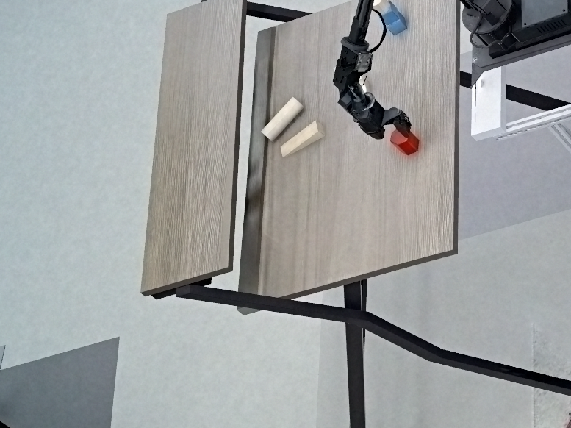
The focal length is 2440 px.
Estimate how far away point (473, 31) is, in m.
4.390
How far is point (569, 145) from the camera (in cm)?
444.0
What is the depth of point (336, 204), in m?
4.484
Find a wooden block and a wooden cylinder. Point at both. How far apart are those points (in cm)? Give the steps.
Wooden block: at (297, 144), depth ≈ 459.4 cm
Wooden cylinder: at (288, 109), depth ≈ 462.9 cm
Offset across the image ≈ 7.1 cm
Depth offset = 462.9 - 459.4 = 3.5 cm
Straight-line distance = √(offset across the image² + depth offset²) = √(7.1² + 3.5²) = 7.9 cm
